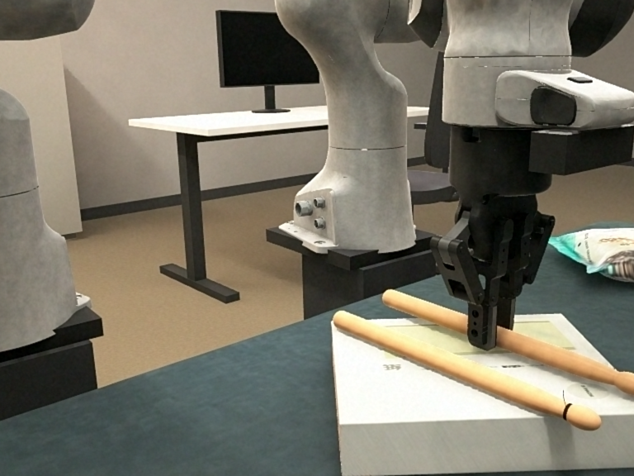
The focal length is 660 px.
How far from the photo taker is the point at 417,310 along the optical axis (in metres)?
0.573

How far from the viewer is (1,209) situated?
60.6 centimetres

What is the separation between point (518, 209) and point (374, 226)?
0.406 m

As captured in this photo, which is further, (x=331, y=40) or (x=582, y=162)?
(x=331, y=40)

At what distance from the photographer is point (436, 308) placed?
0.561m

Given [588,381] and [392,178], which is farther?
[392,178]

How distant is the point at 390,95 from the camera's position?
2.845ft

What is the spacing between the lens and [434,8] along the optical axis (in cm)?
48.8

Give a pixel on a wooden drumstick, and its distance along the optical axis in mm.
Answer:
(532, 347), 489 mm

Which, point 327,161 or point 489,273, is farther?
point 327,161

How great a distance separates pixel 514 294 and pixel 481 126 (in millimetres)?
145

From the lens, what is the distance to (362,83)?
33.63 inches

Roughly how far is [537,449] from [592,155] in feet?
0.637

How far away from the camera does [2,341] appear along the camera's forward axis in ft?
2.019

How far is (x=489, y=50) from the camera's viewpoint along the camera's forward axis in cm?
43.4

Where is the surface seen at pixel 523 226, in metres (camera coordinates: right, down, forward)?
(0.156, -0.009, 0.493)

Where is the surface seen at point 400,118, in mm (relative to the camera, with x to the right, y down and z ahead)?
(113, -161, 888)

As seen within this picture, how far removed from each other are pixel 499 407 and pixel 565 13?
0.267 metres
